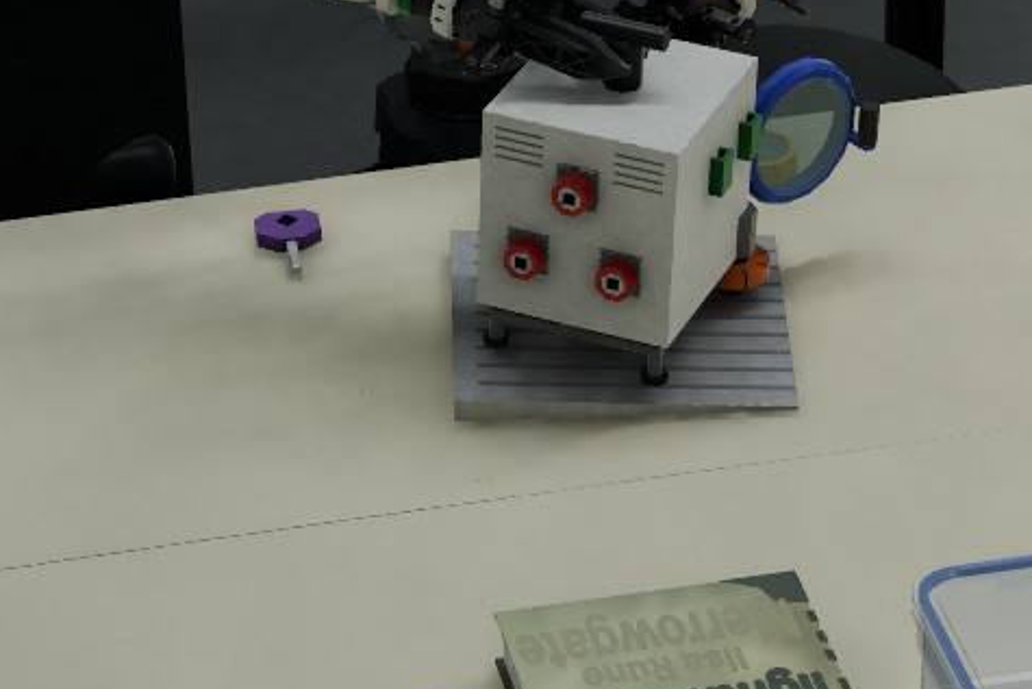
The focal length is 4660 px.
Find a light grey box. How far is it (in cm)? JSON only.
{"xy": [661, 185], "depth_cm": 264.6}
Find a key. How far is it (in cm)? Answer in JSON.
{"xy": [287, 237], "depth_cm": 288.0}
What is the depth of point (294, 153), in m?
4.59
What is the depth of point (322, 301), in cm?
283.4
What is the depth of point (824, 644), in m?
2.45
